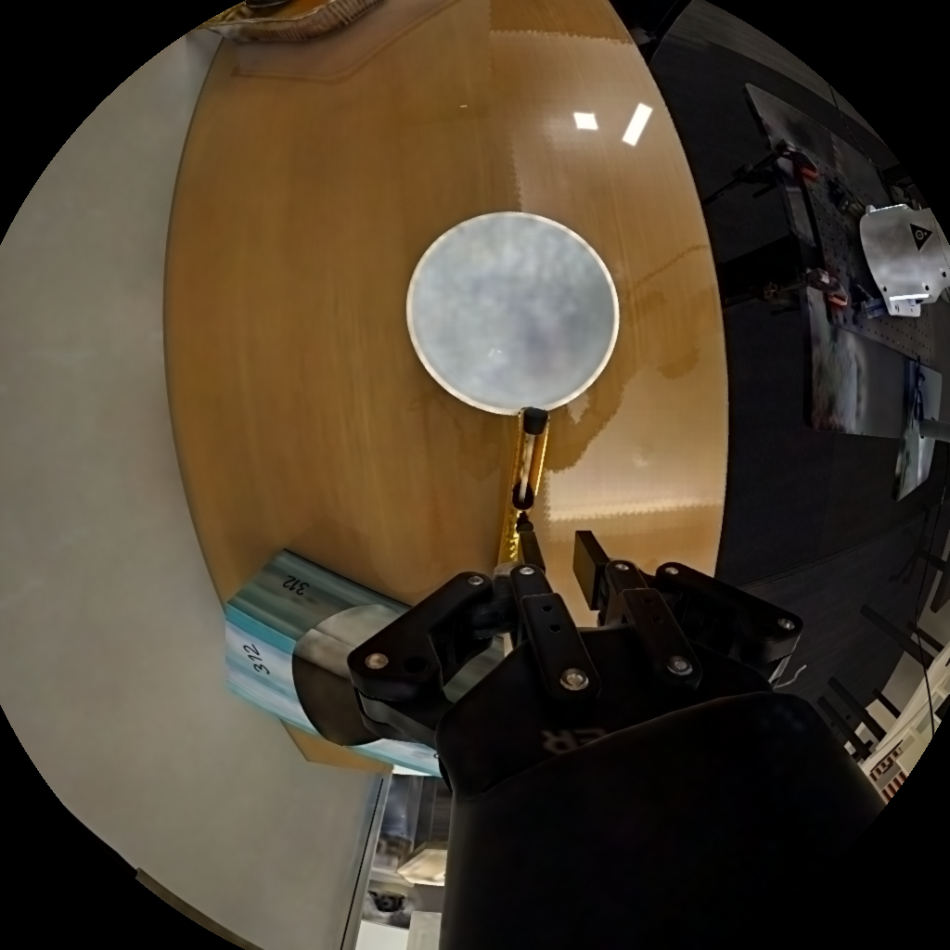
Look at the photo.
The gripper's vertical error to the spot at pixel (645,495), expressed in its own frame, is 0.4 inches down.
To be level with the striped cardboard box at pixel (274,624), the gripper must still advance 1.1 inches.
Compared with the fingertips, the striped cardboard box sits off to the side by 7.2 inches to the left.
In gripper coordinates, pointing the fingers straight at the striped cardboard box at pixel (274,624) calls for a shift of 7.2 inches to the left and 3.3 inches down.
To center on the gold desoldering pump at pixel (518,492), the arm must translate left.
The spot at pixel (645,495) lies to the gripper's right.
